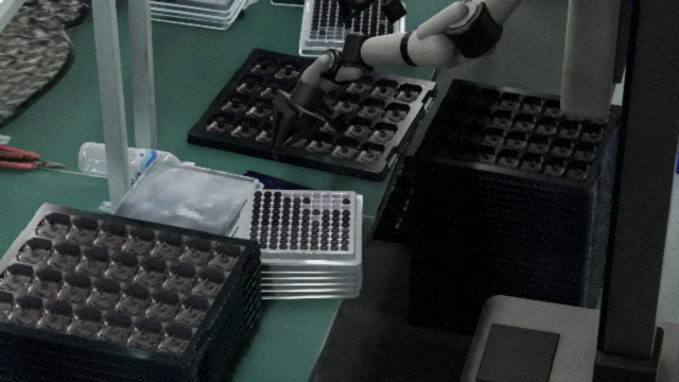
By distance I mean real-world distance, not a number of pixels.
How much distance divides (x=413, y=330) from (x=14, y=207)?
1245 millimetres

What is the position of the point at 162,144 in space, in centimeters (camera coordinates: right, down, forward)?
(-34.6, -9.1, 400.1)

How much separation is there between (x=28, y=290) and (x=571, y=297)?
5.187 feet

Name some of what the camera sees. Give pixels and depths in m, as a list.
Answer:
- black tray (80, 301): 3.349 m
- translucent tray (308, 279): 3.564 m

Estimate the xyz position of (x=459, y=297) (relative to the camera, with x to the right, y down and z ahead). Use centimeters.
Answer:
(27.6, 24.4, 467.6)

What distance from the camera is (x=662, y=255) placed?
4057mm

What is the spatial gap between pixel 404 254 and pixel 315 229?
1.407m

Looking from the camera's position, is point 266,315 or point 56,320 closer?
point 56,320

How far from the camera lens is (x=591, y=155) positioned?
14.908ft

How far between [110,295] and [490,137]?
144.4 cm

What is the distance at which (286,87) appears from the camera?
4173mm

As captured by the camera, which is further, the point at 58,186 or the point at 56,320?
the point at 58,186

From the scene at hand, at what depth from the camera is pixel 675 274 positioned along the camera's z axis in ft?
16.189

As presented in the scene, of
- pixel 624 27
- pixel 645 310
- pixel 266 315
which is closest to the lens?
pixel 266 315

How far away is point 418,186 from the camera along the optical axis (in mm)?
4543

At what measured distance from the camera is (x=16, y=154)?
3.925m

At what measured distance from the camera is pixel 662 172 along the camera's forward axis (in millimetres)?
3952

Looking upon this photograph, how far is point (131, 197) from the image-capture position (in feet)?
12.180
